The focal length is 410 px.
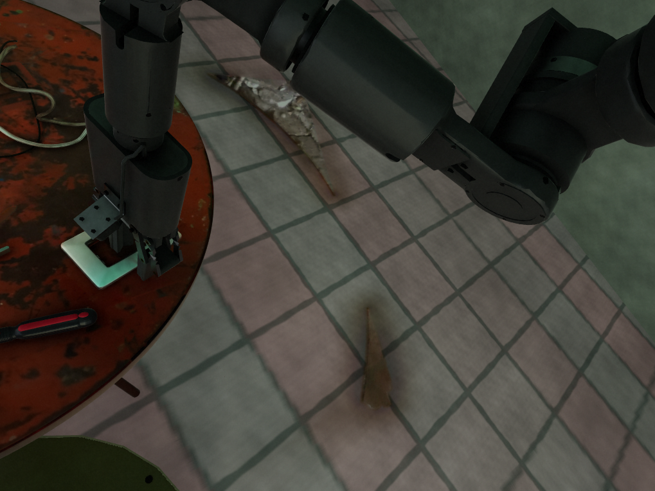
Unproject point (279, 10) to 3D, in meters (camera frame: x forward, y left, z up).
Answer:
(0.236, 0.028, 0.136)

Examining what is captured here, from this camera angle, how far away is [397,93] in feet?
0.817

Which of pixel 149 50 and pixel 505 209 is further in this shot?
pixel 505 209

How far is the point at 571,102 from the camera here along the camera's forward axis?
0.261 m

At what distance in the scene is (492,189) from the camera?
29.8cm

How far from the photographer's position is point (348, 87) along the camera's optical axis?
0.817 ft

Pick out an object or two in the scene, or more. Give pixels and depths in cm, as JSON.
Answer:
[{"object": "long cream cord", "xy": [0, 130], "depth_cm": 51.6}]

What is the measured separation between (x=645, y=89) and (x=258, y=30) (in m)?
0.221

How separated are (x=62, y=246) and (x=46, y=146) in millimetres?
152

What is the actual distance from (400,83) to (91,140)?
0.256m

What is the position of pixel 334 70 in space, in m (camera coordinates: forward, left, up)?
(0.244, -0.004, 0.105)

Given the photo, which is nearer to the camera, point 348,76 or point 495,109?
point 348,76

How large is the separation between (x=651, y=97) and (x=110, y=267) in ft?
1.682

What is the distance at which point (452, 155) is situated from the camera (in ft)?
0.920

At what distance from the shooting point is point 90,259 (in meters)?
0.479

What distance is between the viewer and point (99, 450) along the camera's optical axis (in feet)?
2.297

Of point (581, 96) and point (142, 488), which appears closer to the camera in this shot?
point (581, 96)

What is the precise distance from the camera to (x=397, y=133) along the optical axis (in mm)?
262
